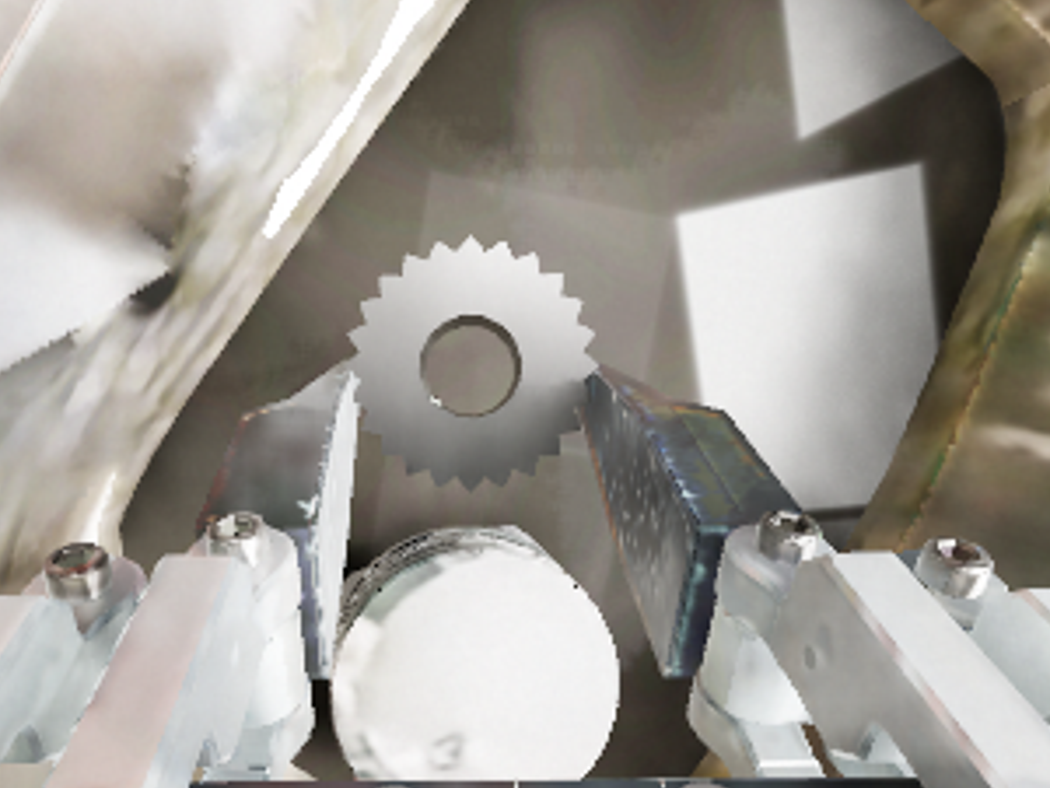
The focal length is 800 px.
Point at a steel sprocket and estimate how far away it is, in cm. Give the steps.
Pixel: (425, 320)
Endpoints: (438, 241), (505, 482)
Size in pixels = √((505 - 438)² + (482 - 241)²) = 250 px
True size ≈ 3.8 cm
Depth = focal length · true size / size in pixels = 800 · 3.8 / 250 = 12.2 cm
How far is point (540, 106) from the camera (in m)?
0.195
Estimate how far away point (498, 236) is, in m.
0.198
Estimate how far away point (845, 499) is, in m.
0.215
